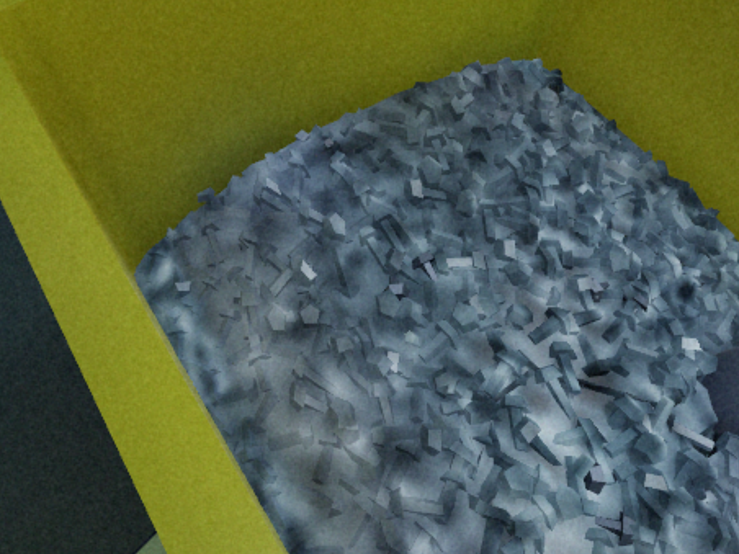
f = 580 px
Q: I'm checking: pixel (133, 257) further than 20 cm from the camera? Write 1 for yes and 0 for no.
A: 0
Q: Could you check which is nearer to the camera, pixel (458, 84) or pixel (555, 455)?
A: pixel (555, 455)
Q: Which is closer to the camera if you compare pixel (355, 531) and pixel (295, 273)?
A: pixel (355, 531)
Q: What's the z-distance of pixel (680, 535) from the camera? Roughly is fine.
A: ~8 cm
